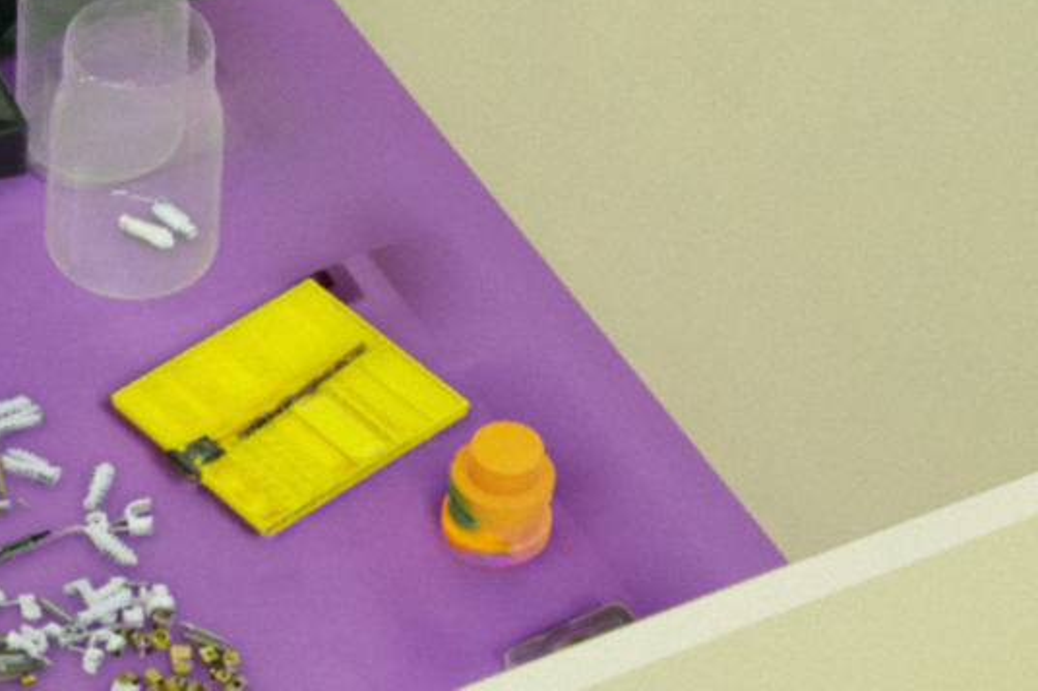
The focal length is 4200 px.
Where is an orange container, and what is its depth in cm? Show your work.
Location: (496, 471)
Edges: (492, 566), (504, 422)
Size in pixels = sqrt((504 - 492)^2 + (566 - 422)^2) = 144 px
Actual size ≈ 7.3 cm
Depth = focal length * actual size / size in pixels = 4200 * 7.3 / 144 = 212.9 cm
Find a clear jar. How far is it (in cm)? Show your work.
Location: (126, 246)
Edges: (48, 142), (222, 150)
Size in pixels = sqrt((222 - 48)^2 + (150 - 142)^2) = 174 px
Actual size ≈ 9.0 cm
Depth = focal length * actual size / size in pixels = 4200 * 9.0 / 174 = 217.2 cm
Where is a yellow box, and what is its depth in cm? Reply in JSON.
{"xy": [347, 390], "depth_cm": 216.1}
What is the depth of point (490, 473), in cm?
205.6
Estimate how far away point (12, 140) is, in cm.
226.9
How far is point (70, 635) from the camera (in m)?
2.04
